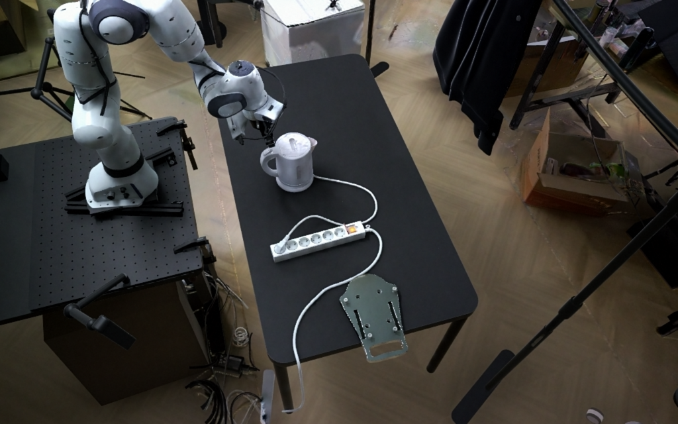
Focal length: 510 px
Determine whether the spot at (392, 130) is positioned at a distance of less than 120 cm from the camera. Nope.
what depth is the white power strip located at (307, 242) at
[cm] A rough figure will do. 171
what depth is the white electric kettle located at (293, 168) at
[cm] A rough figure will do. 175
